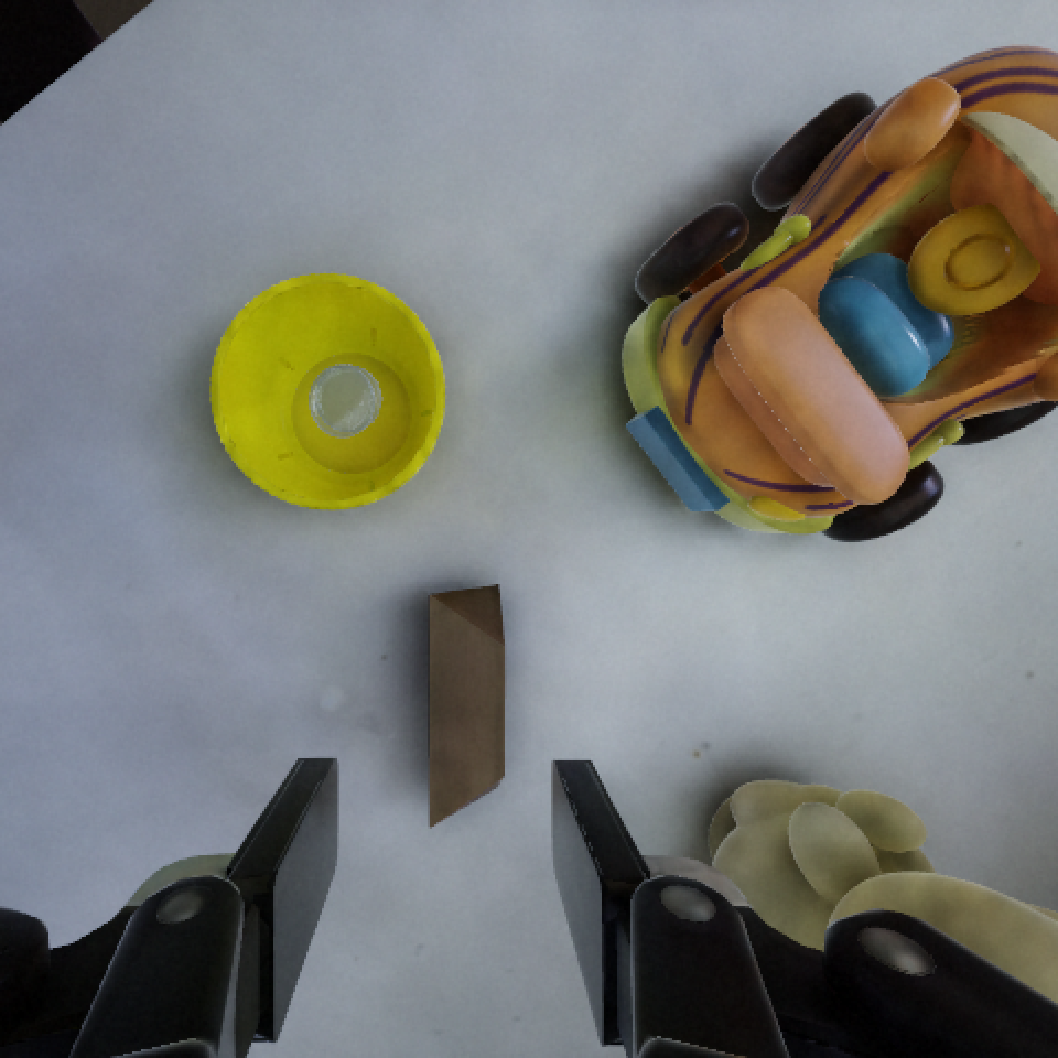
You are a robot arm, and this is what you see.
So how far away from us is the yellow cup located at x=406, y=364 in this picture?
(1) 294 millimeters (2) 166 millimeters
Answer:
2
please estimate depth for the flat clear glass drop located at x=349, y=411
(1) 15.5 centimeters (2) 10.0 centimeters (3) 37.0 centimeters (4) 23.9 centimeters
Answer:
1
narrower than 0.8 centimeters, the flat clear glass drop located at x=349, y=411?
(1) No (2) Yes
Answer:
1
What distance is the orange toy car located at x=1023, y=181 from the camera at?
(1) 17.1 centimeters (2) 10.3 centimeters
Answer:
2
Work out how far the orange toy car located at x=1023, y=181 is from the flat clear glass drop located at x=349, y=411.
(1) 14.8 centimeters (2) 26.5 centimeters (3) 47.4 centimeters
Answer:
1
